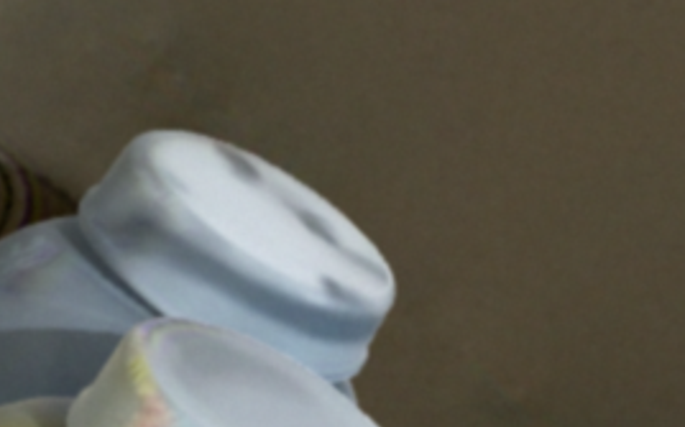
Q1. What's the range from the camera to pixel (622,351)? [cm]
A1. ~93.9 cm

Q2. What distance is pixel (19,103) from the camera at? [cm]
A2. ~91.8 cm

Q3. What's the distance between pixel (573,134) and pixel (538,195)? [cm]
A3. ~1.5 cm

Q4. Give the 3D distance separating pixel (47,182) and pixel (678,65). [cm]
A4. ~13.0 cm

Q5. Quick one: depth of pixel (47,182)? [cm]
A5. ~92.4 cm

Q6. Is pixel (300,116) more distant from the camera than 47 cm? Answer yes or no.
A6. yes

